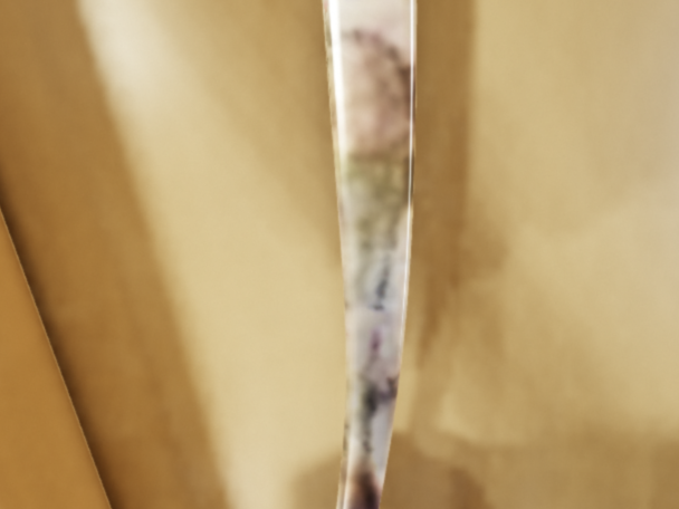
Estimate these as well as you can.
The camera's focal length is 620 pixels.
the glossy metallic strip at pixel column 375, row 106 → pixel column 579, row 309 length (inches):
3.6
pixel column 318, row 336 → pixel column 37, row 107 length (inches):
3.4
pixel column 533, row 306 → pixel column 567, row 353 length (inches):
0.7
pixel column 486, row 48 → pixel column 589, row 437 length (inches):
4.2
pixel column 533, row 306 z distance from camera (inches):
6.2
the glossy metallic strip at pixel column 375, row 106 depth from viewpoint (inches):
3.7
